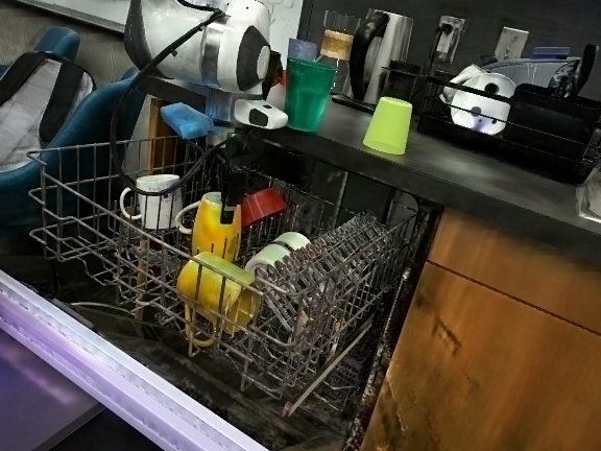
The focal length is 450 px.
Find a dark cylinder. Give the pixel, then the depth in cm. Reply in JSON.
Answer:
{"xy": [405, 81], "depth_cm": 102.3}

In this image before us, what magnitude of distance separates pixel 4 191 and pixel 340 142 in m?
0.821

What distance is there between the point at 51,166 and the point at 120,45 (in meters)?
1.205

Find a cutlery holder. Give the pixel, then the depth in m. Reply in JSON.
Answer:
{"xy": [535, 100], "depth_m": 0.822}

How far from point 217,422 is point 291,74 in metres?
0.595

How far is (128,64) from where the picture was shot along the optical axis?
208.7cm

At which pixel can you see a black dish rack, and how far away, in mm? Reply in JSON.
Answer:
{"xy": [506, 150], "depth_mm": 889}

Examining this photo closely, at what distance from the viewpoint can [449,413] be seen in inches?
31.92

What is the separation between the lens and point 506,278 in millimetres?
696

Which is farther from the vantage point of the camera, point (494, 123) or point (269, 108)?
point (494, 123)

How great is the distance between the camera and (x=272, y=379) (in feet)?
3.931

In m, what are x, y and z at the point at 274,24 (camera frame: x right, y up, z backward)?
(-0.090, 0.726, -1.630)

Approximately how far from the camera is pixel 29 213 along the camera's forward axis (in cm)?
113.9

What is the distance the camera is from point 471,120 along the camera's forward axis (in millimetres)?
973

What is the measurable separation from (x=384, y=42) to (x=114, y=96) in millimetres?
680

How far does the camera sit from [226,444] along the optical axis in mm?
290

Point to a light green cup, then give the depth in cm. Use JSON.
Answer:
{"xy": [389, 128], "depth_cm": 75.1}

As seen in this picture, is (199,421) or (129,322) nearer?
(199,421)

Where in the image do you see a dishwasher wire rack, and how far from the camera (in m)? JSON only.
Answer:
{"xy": [308, 217], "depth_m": 0.979}

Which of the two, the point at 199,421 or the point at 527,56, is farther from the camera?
the point at 527,56

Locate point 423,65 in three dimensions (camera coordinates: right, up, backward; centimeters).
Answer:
(34.5, 45.0, -124.4)

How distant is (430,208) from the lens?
29.93 inches

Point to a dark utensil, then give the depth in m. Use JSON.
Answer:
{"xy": [589, 58], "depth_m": 0.721}
